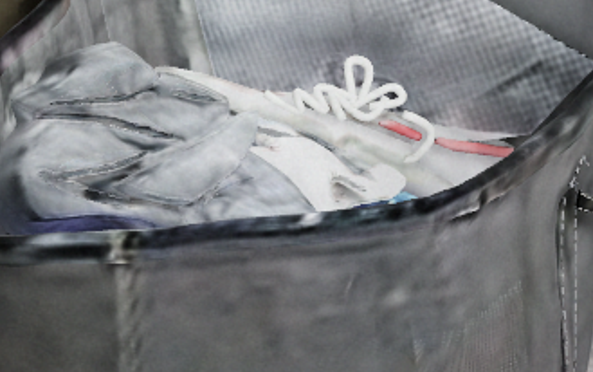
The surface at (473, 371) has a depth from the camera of 92.2 cm.
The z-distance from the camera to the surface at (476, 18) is 113.9 cm.
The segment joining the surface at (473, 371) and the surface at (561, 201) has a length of 10.0 cm.
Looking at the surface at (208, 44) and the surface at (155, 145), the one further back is the surface at (208, 44).
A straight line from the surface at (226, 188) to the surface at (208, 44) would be 24.9 cm long.
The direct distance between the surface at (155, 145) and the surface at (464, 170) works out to 22.1 cm.
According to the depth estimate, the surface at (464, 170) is 115.3 cm from the camera.
